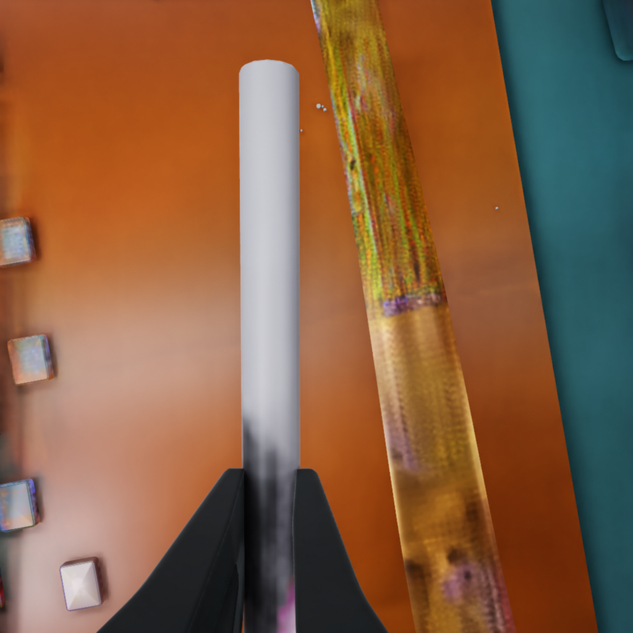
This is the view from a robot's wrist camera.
**How far is it from the slender whitish rod @ column 279, row 224 over to the point at column 590, row 355 (mm)?**
108

**Which is the more distant of the slender whitish rod @ column 279, row 224 and the point at column 334, row 353?**
point at column 334, row 353

**How far away does the point at column 81, row 118 sit from the point where this was shot (mm)?**
153

**Estimate the true distance between the point at column 81, row 118 and the point at column 552, row 123. Use mm.**
125

**What distance is there between the point at column 334, row 353 and the point at column 589, row 122 (mm)?**
94

